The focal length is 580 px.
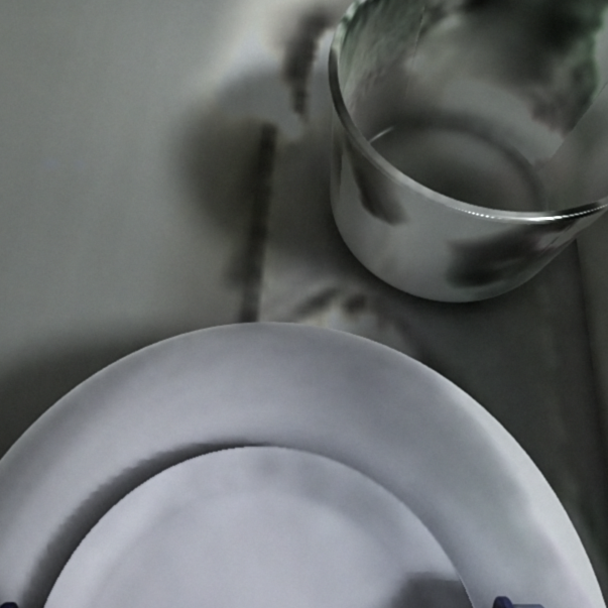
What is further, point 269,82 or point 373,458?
point 269,82

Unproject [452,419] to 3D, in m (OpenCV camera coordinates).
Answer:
(0.031, 0.024, 0.122)

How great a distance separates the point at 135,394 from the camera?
11.9 cm

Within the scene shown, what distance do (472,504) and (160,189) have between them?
0.621 ft

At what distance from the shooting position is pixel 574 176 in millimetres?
231

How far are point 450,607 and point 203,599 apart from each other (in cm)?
4.0

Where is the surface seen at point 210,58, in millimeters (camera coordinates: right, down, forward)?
(-46, -119, 278)

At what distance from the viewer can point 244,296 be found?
0.753 ft

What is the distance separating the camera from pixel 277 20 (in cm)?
28.9

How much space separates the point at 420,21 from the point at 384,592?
0.649 feet

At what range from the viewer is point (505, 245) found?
0.176 metres

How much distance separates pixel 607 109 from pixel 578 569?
16.2 centimetres

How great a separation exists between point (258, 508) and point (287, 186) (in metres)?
0.174

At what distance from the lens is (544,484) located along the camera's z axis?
0.129 meters

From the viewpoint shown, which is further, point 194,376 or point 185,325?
point 185,325

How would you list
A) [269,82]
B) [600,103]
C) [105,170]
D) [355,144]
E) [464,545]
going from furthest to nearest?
1. [269,82]
2. [105,170]
3. [600,103]
4. [355,144]
5. [464,545]

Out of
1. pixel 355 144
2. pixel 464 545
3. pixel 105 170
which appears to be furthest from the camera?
pixel 105 170

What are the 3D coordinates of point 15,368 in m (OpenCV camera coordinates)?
(-0.110, 0.025, 0.215)

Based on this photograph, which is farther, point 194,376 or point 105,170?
point 105,170

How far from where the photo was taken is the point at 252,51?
11.03 inches

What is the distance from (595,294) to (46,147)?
9.42 inches

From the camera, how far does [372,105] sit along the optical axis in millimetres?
243

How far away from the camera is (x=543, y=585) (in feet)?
0.348
